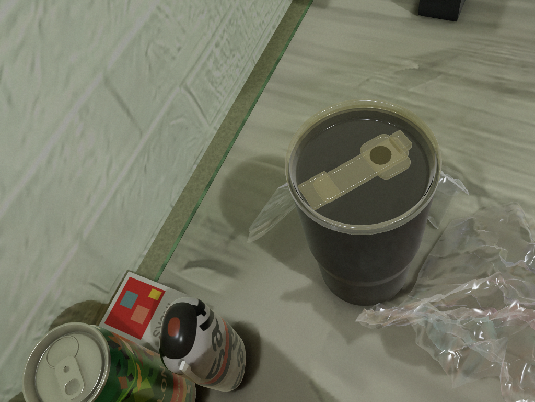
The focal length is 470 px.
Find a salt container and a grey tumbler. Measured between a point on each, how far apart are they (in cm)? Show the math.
Salt container: pixel (209, 343), depth ≈ 28.8 cm
Grey tumbler: pixel (360, 276), depth ≈ 30.6 cm
Offset in the image plane ≈ 10.3 cm
Depth offset = 30.6 − 28.8 = 1.8 cm
Straight-line distance = √(offset in the image plane² + depth offset²) = √(10.3² + 1.8²) = 10.5 cm
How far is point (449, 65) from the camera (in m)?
0.484
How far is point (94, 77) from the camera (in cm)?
32.4
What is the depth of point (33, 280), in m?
0.329
